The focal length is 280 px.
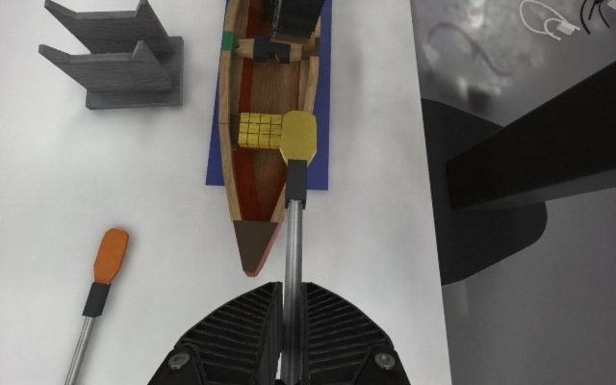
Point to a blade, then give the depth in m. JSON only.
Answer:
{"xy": [301, 130], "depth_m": 0.191}

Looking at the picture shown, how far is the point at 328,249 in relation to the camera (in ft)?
0.949

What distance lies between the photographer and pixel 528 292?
102.3cm

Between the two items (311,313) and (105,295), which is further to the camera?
(105,295)

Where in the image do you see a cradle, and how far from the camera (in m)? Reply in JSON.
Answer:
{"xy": [142, 78], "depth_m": 0.285}

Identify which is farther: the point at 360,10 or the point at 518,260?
the point at 518,260

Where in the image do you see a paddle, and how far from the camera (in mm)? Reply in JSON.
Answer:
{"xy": [116, 250], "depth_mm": 273}

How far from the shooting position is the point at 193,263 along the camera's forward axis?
0.281 meters

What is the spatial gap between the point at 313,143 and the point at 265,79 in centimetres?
17.4

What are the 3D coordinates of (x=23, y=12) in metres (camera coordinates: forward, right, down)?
(0.331, -0.337, -0.214)

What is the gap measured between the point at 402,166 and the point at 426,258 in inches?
3.97

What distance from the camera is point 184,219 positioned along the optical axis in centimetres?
29.0

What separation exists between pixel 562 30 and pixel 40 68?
1822 mm

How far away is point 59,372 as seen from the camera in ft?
0.843

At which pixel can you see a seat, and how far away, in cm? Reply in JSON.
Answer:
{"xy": [269, 124], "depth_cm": 25.6}

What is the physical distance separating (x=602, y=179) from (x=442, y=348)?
1.398 ft

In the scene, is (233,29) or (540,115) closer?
(233,29)

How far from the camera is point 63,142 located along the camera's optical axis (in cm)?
30.1

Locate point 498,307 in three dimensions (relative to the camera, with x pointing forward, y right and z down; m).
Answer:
(1.008, 0.686, 0.415)

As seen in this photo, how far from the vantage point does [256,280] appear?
11.04 inches

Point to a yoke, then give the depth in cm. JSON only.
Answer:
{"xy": [285, 52], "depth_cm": 27.2}

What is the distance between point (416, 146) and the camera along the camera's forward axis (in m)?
0.316
